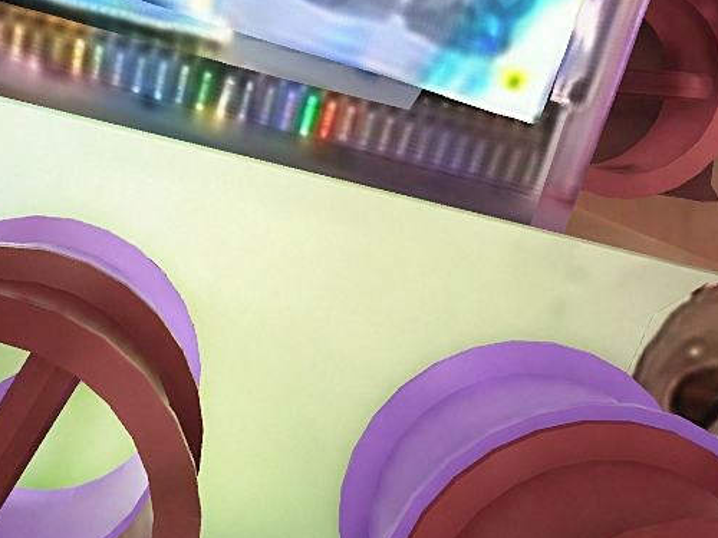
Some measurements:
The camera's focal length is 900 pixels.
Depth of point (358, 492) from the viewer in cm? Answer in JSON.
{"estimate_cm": 35.0}
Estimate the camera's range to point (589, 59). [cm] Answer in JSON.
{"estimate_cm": 35.6}
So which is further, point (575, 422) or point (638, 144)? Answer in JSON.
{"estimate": "point (638, 144)"}
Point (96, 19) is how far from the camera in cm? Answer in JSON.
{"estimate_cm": 32.3}
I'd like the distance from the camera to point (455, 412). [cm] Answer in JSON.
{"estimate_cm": 33.1}
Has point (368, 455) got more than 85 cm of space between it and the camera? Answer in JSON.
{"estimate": false}
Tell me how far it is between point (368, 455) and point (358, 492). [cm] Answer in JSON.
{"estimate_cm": 1.5}
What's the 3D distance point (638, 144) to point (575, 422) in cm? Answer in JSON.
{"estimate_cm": 28.6}
